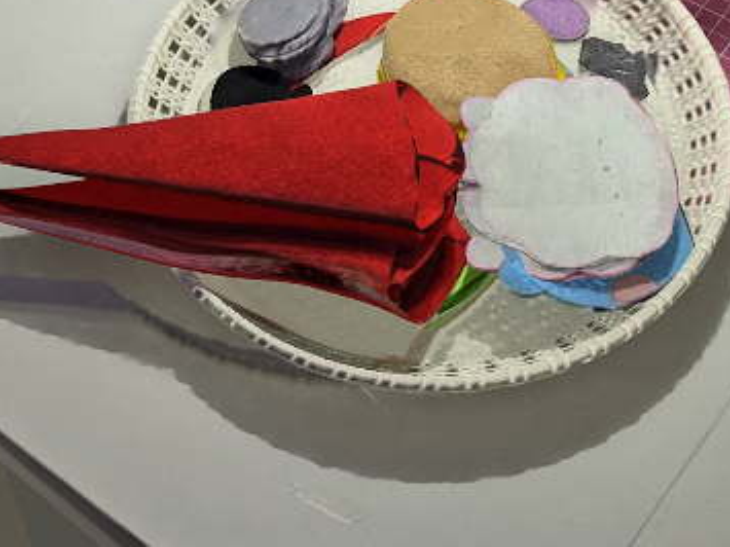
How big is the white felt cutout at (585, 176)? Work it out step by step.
Real size: about 8.7 cm
Endpoints: (462, 185), (676, 171)
Apparent size = sqrt((676 - 462)^2 + (185 - 171)^2) = 214 px
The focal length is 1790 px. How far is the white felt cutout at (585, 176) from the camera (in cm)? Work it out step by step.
Depth = focal length * real size / apparent size = 1790 * 8.7 / 214 = 72.8 cm
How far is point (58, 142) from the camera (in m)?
0.75
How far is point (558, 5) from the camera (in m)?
0.81
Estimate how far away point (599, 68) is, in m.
0.79
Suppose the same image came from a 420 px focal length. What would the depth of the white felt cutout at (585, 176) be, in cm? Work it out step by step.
Depth = focal length * real size / apparent size = 420 * 8.7 / 214 = 17.1 cm
